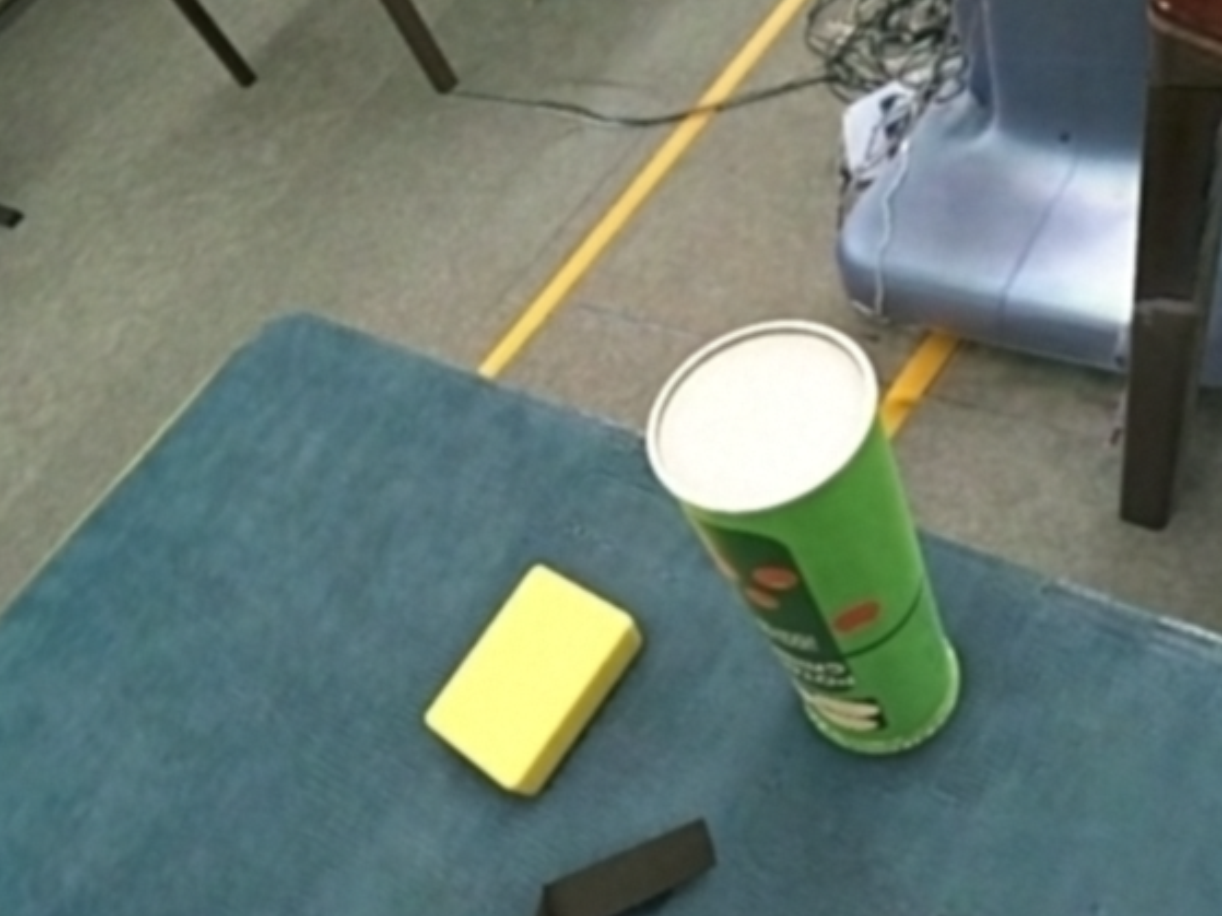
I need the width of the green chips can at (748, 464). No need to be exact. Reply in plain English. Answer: Roughly 6 centimeters.
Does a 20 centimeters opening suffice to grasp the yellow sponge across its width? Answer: yes
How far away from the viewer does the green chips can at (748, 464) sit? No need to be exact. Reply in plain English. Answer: Looks like 26 centimeters.
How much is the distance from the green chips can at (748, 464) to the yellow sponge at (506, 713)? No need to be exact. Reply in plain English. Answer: approx 25 centimeters
